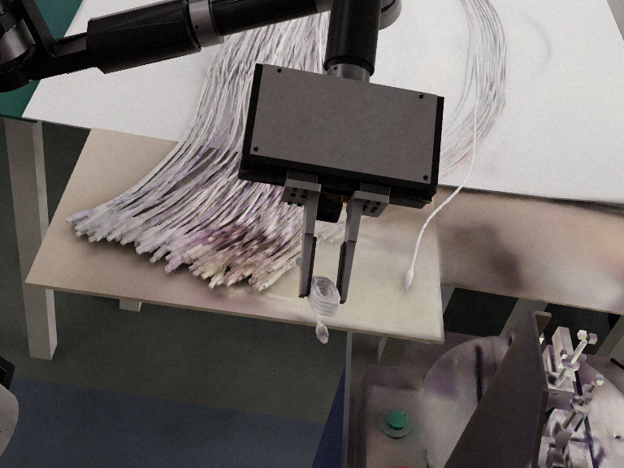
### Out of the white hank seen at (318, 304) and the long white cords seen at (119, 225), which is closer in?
white hank

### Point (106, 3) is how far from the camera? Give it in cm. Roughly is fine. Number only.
117

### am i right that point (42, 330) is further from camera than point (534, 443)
Yes.

